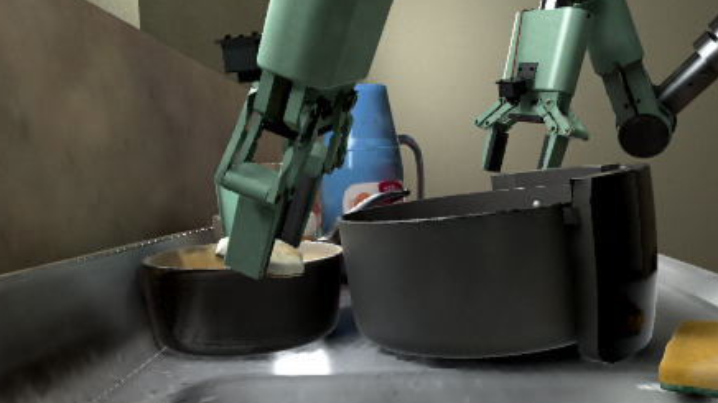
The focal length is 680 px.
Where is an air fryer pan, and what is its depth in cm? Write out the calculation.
Pixel: (491, 265)
Opposite edges: (349, 284), (656, 259)
Size in the image = √((656 - 349)² + (284 - 259)²) = 308 px
Actual size ≈ 22.0 cm
Depth = focal length × actual size / size in the image = 680 × 22.0 / 308 = 48.6 cm
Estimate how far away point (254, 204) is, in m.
0.359
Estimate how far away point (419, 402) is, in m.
0.454
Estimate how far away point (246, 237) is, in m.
0.368
